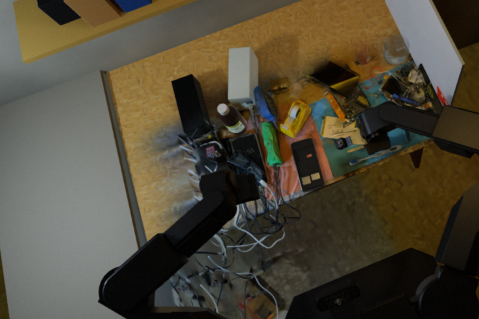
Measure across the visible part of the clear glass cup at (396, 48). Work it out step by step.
Physical size ≈ 8.7 cm
Endpoints: (396, 34), (396, 64)
Apparent size = 64 - 34 = 30 px
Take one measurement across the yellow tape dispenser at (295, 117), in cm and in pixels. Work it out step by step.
Physical size ≈ 10.6 cm
Endpoints: (285, 134), (304, 103)
Apparent size = √((304 - 285)² + (134 - 103)²) = 36 px
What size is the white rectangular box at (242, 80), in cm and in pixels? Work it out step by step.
Physical size ≈ 18.5 cm
Endpoints: (242, 110), (243, 47)
Apparent size = √((243 - 242)² + (110 - 47)²) = 63 px
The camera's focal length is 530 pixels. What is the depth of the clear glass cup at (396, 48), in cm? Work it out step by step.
Distance from the camera = focal length × physical size / apparent size = 530 × 8.7 / 30 = 153.7 cm
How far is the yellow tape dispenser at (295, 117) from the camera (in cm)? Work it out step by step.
Distance from the camera = focal length × physical size / apparent size = 530 × 10.6 / 36 = 156.1 cm
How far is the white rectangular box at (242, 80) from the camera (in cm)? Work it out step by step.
Distance from the camera = focal length × physical size / apparent size = 530 × 18.5 / 63 = 155.6 cm
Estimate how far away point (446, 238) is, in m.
1.130
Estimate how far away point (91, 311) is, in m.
1.505
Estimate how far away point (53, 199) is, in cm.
161.2
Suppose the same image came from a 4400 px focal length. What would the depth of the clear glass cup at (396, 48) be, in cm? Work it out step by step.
Distance from the camera = focal length × physical size / apparent size = 4400 × 8.7 / 30 = 1276.0 cm
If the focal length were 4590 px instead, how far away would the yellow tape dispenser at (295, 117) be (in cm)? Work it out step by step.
Distance from the camera = focal length × physical size / apparent size = 4590 × 10.6 / 36 = 1351.5 cm
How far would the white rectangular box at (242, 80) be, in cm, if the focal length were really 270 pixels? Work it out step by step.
Distance from the camera = focal length × physical size / apparent size = 270 × 18.5 / 63 = 79.3 cm
